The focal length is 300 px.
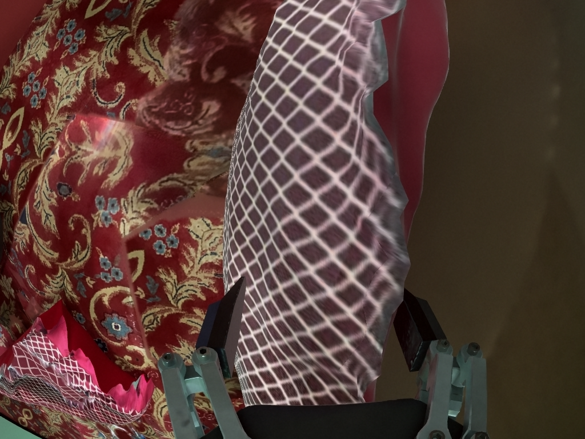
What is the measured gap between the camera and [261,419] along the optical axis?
77mm

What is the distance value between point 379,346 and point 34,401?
0.866 metres

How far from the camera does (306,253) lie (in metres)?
0.143

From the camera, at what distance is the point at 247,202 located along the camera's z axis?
18.7cm

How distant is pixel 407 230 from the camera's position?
13.8cm

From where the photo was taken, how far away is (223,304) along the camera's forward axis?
130mm

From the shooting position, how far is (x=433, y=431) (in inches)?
2.47

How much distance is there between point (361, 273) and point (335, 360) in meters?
0.051

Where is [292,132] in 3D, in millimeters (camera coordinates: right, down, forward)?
(0, -41, 141)

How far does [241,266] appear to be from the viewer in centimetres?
20.2

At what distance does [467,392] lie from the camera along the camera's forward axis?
0.257 feet

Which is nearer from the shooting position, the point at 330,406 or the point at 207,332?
the point at 330,406

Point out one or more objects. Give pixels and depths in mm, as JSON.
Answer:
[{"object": "red cushion", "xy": [52, 351], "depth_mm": 440}]

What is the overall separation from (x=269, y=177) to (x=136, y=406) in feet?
2.144

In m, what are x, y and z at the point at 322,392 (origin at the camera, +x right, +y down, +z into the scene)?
(0.017, 0.100, 0.156)

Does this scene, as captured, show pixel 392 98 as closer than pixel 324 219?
Yes

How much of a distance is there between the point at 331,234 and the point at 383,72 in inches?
2.85

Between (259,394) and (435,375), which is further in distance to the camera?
(259,394)
